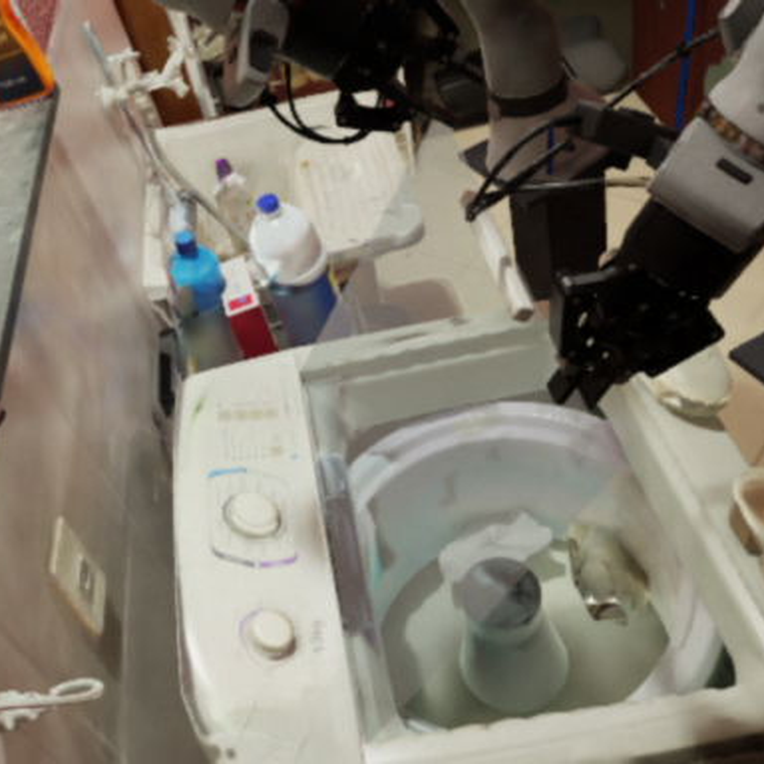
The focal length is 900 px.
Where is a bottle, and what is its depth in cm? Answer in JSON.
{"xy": [299, 309], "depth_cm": 132.0}
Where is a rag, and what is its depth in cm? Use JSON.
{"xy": [595, 579], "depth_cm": 122.6}
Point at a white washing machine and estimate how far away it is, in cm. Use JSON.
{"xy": [311, 723], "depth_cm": 83.1}
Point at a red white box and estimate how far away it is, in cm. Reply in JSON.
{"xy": [241, 287], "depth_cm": 133.2}
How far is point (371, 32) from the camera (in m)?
0.745
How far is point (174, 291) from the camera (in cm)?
132.4
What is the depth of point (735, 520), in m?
0.912
